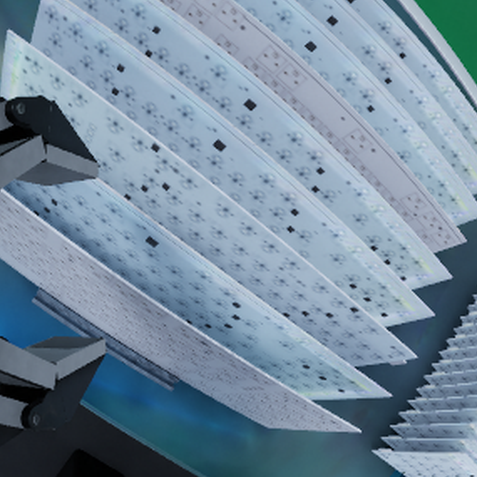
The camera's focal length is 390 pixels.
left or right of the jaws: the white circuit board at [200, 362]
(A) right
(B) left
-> (A) right
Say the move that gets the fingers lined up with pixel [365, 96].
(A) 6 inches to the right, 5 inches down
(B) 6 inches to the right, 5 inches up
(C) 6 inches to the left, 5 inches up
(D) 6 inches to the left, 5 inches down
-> (B) 6 inches to the right, 5 inches up
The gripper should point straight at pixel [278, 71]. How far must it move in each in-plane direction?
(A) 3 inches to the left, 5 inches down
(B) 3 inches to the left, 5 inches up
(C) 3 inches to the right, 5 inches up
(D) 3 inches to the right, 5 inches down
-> (C) 3 inches to the right, 5 inches up
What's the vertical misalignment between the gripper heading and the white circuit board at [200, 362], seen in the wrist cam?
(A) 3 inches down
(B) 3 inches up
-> (A) 3 inches down
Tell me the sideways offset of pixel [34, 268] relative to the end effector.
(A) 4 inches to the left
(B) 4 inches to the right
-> (A) 4 inches to the left
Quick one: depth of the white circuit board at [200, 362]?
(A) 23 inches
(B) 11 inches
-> (B) 11 inches
